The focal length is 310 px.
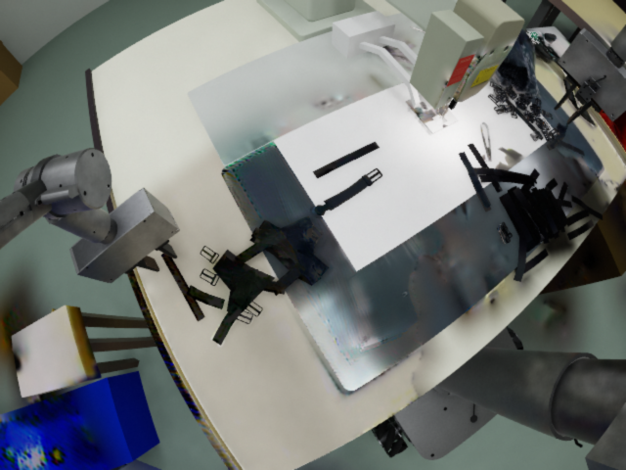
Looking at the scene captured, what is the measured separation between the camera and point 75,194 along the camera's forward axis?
187 millimetres

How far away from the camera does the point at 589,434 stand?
0.23 m

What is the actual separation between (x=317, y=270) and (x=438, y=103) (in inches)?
13.62

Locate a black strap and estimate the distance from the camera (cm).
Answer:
(200, 315), 50.4 cm

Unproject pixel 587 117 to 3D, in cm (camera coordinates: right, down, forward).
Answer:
(87.0, -37.4, 64.0)

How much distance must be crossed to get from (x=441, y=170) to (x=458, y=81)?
8.00 inches

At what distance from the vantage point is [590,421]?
237 mm

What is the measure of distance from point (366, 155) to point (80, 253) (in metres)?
0.52

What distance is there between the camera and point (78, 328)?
0.51 m

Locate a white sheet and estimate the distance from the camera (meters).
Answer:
(377,216), 0.544 meters

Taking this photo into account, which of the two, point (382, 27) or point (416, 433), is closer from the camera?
point (382, 27)

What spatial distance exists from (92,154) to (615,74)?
0.71 meters

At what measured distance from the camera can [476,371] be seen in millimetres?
591

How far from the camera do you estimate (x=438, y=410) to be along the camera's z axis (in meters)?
0.82

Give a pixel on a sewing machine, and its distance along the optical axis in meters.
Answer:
(454, 41), 0.325 meters

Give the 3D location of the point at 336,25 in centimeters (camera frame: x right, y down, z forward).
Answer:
(5.6, -49.2, 60.3)

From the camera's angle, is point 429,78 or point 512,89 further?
point 512,89

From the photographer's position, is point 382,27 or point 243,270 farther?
point 382,27

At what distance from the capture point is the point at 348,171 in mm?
569

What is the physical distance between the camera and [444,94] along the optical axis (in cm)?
42.1
